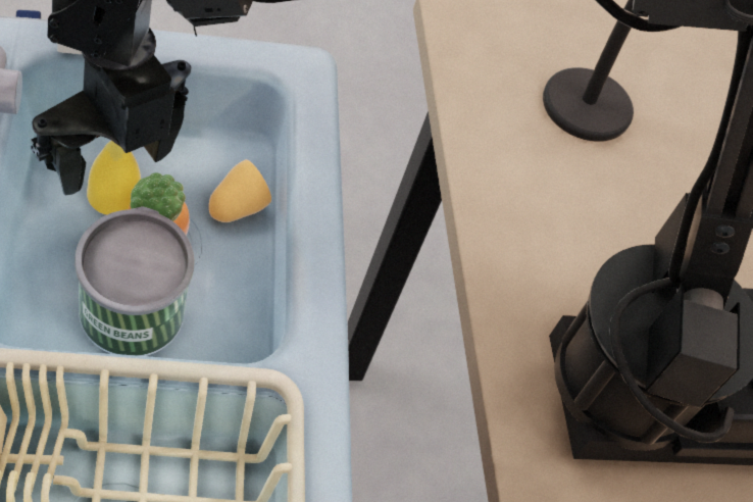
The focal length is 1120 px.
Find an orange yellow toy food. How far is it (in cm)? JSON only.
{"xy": [242, 184], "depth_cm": 68.6}
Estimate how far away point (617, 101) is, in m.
0.89
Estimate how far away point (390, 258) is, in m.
1.22
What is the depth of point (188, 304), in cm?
66.5
